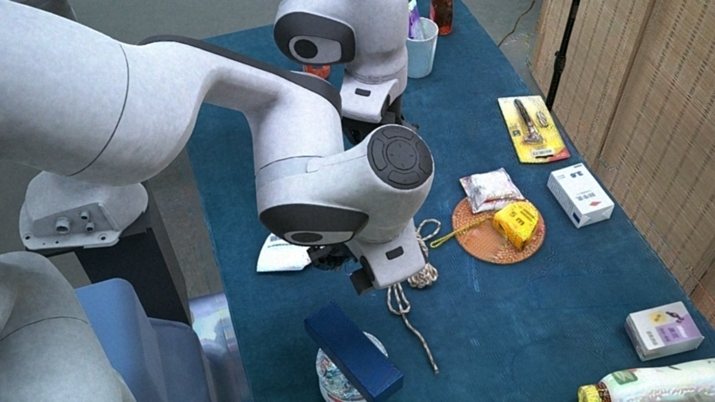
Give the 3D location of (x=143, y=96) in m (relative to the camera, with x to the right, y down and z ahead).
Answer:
(-0.154, -0.075, 0.503)

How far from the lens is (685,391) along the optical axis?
0.96m

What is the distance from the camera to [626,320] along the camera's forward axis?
1074mm

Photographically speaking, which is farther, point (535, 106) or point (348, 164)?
point (535, 106)

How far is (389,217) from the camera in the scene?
2.328 ft

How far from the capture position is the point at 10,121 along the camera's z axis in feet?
1.46

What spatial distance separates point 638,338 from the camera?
104.2 centimetres

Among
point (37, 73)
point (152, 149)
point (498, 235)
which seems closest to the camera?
point (37, 73)

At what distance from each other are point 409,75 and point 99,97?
1.07m

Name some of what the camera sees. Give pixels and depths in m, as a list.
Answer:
- blue long box [370,360]: 0.943 m
- yellow razor package [534,137]: 1.339 m

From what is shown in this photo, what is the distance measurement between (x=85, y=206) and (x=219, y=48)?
64.5 cm

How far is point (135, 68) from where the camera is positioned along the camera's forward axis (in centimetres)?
50.5

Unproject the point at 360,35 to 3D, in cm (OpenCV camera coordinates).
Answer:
(0.3, -21.4, 90.2)

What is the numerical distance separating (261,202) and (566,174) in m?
0.73

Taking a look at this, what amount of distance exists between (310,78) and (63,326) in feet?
1.14

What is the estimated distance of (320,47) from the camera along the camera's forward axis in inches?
35.65

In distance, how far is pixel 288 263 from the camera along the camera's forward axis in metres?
1.16

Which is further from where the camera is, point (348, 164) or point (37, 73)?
point (348, 164)
